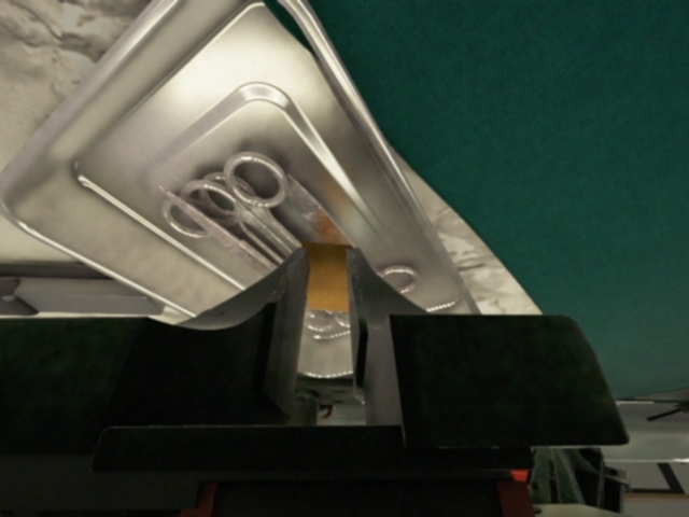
Q1. What is the distance between the camera and the silver surgical instrument seen at [251, 213]?
(A) 102mm
(B) 151mm
A1. (B) 151mm

Q2. Compute the norm of the vector from the spot at pixel [444, 350] to the silver surgical instrument seen at [251, 213].
(A) 65mm
(B) 581mm
(C) 135mm
(D) 280mm
A2. (C) 135mm

Q3. Does the camera see the spot at pixel [42, 156] at a greater distance than the spot at pixel [548, 199]?
(A) No
(B) Yes
A3. (A) No

Q4. Is the spot at pixel [262, 391] nearer than 30mm to the camera or not?
(A) No
(B) Yes
A4. (A) No

Q5. Give the depth of the spot at pixel [95, 86] relative to the camera.
(A) 23mm
(B) 45mm
(C) 88mm
A5. (C) 88mm

Q6. In terms of distance from the camera, does the spot at pixel [76, 60] exceed the spot at pixel [444, 350]?
(A) Yes
(B) No
A6. (A) Yes

